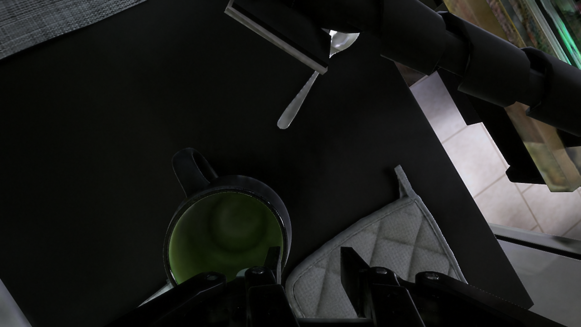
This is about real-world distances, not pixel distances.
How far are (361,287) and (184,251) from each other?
6.79 inches

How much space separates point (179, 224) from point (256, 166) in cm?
10.6

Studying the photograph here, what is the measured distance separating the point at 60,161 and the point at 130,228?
0.329ft

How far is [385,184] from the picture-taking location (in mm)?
313

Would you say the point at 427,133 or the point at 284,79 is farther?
the point at 427,133

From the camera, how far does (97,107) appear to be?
0.874 feet

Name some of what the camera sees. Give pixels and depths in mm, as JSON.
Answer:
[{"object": "silver utensil", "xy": [295, 106], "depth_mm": 296}]

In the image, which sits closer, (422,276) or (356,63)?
(422,276)

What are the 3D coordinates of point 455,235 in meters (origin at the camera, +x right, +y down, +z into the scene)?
(0.219, 0.096, 0.324)

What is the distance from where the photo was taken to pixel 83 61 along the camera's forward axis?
0.875ft

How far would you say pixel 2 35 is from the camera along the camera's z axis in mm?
252

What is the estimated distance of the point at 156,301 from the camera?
3.15 inches

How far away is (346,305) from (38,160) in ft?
1.217

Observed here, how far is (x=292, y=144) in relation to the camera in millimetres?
297

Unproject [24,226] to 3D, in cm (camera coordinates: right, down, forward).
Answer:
(-27.1, 6.4, 25.0)

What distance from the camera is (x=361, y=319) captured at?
73 millimetres

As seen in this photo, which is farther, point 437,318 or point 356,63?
point 356,63

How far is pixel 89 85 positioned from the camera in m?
0.266
